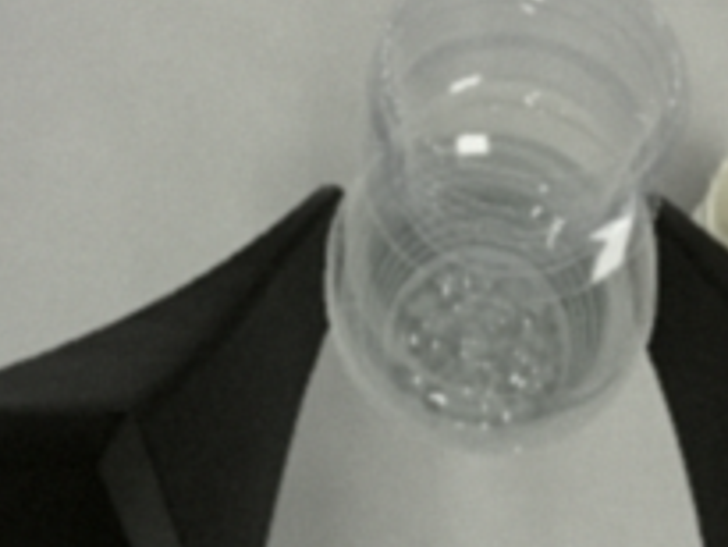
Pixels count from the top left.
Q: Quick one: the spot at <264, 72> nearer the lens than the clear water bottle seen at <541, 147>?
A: no
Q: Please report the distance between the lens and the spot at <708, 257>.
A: 7.9 cm
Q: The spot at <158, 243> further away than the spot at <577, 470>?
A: yes
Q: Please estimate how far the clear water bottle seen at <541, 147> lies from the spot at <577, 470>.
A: 19.2 cm
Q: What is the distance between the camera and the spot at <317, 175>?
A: 30.6 cm
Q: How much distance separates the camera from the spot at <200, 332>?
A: 7.4 cm
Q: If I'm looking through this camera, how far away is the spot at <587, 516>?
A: 25.0 cm
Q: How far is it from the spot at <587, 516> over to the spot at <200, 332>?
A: 23.2 cm
